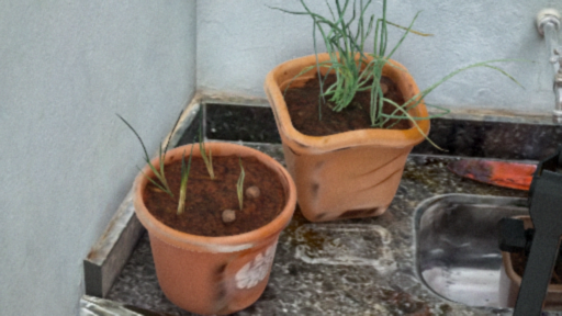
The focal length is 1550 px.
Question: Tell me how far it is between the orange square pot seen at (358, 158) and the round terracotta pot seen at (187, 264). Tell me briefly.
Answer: Approximately 0.37 meters.

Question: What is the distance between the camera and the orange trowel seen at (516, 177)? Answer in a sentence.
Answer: The orange trowel seen at (516, 177) sits about 2.86 meters away.

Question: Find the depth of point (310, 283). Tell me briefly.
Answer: Close to 2.61 meters.

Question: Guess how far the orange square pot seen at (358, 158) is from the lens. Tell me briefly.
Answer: 2.62 meters, roughly.

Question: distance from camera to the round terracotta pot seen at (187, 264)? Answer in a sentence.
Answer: I'd estimate 2.45 meters.

